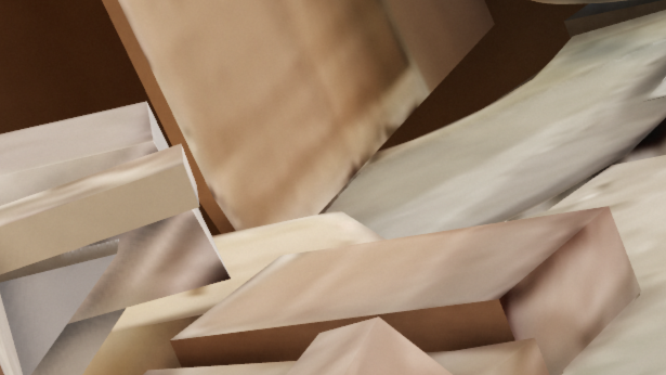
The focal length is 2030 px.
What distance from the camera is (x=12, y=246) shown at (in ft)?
0.836

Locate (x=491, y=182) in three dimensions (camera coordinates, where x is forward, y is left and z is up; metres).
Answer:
(0.393, -0.031, 0.001)

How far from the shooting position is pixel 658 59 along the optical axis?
438 millimetres

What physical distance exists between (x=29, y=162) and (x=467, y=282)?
0.063 metres

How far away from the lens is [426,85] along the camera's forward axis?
0.500m

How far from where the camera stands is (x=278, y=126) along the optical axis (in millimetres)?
415

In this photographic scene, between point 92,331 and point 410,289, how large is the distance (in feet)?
0.158

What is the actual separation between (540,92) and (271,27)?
64 mm

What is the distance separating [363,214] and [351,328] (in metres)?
0.165

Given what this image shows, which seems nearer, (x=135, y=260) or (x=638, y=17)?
(x=135, y=260)

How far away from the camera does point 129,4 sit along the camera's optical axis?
0.376 meters

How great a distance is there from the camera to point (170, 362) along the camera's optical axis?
336 millimetres

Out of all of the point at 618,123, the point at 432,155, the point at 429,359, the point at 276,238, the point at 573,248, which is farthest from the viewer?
the point at 432,155

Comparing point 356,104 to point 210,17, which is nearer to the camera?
point 210,17

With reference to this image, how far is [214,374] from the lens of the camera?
0.296 m

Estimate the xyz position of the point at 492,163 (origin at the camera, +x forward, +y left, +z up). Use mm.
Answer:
(407, -32, 5)

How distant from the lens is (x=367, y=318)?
0.285 m

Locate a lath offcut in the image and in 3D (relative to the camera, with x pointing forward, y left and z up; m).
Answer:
[20, 233], at (0.254, 0.039, -0.006)
